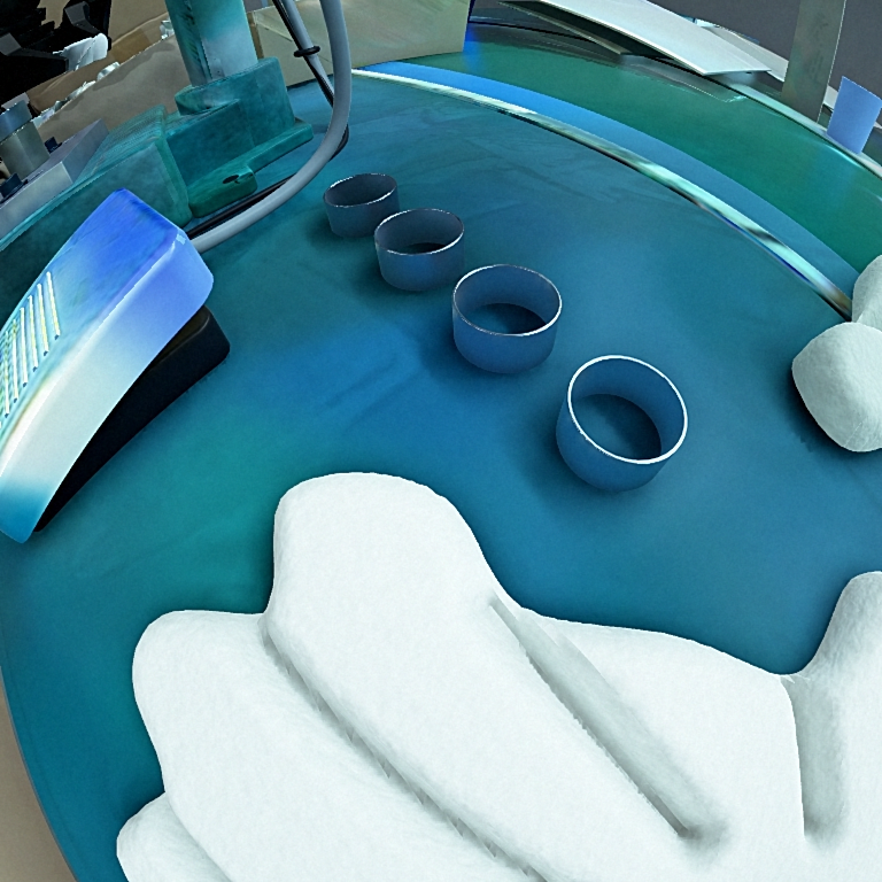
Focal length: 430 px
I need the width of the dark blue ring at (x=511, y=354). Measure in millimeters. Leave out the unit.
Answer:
21
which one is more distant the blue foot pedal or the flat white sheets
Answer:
flat white sheets
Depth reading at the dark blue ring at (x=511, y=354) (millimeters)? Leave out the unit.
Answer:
79
